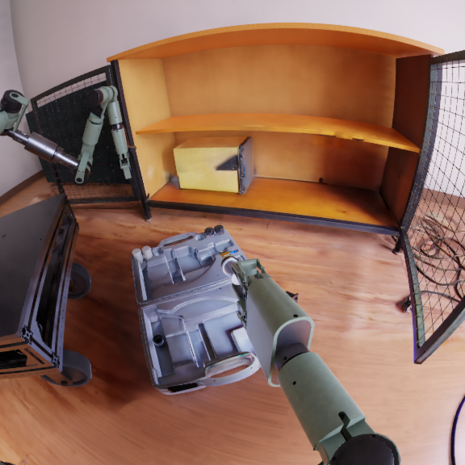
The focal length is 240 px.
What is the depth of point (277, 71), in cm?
88.0
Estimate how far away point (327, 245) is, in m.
0.891
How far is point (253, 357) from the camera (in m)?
0.501
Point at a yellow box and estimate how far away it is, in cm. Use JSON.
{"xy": [236, 169], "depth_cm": 101.5}
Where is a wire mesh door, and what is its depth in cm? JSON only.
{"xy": [461, 312], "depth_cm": 22.9}
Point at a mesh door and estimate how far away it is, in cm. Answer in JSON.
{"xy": [109, 69], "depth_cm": 74.7}
